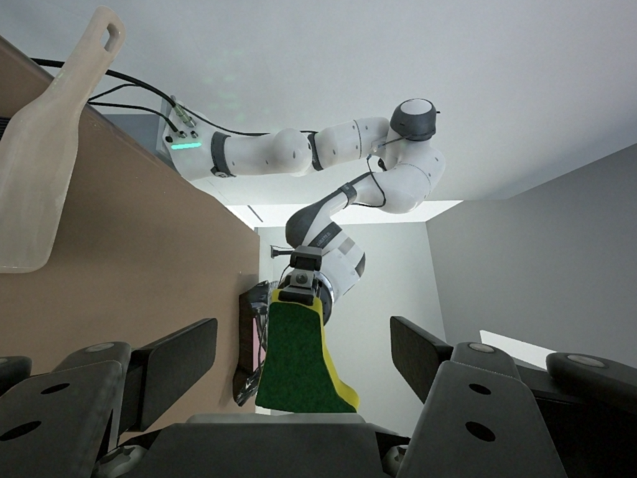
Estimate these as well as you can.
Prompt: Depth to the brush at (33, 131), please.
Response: The brush at (33, 131) appears at a camera distance of 15.8 cm.

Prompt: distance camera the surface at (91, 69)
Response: The z-distance from the camera to the surface at (91, 69) is 18.8 cm.

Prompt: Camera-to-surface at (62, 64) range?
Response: From the viewpoint of this photo, the surface at (62, 64) is 37.3 cm away.

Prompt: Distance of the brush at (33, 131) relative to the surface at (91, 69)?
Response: As the crow flies, the surface at (91, 69) to the brush at (33, 131) is 8.6 cm.

